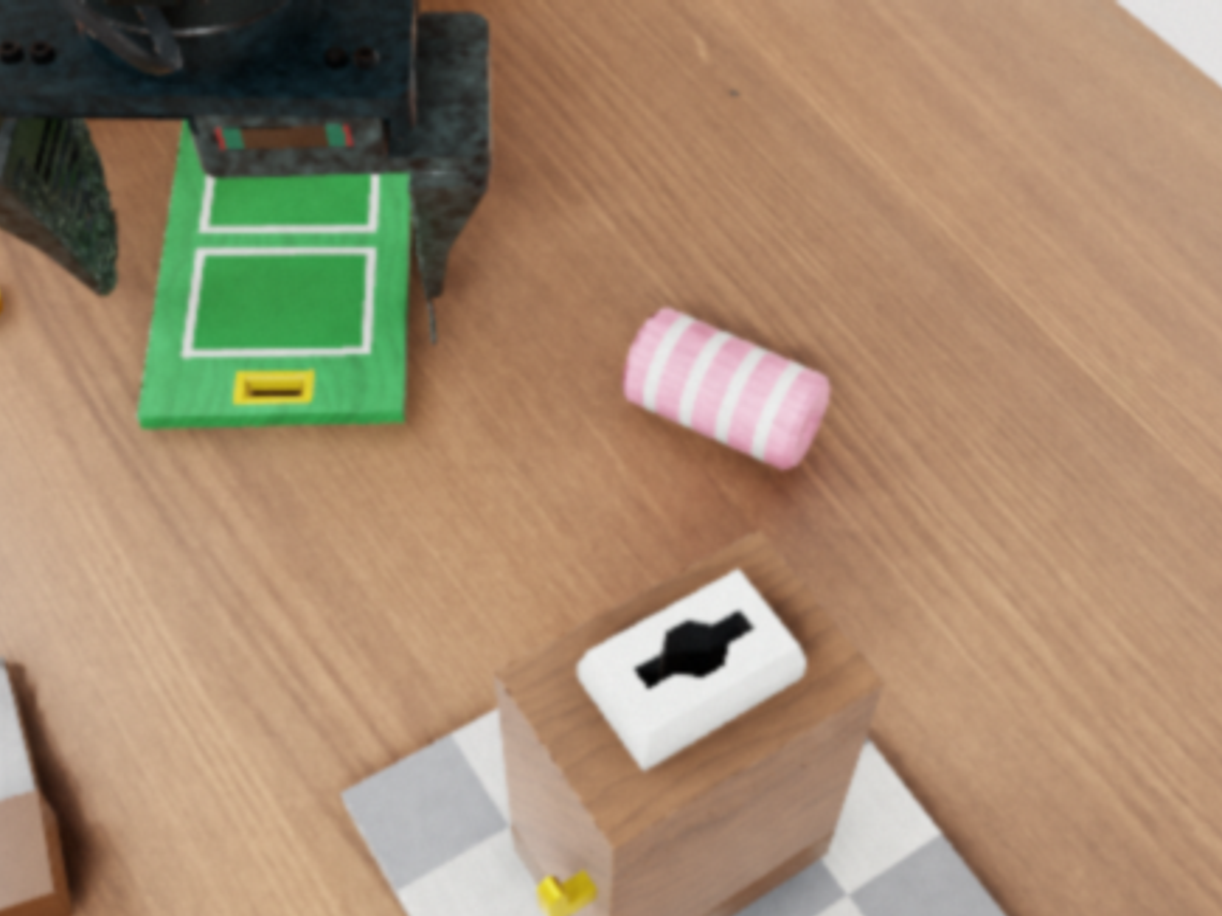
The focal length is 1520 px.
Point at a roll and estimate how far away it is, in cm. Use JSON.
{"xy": [754, 400], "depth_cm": 43.7}
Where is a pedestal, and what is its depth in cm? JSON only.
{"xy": [698, 771], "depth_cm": 29.0}
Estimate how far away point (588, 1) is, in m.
0.573
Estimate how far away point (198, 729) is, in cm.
38.9
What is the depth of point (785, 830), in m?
0.340
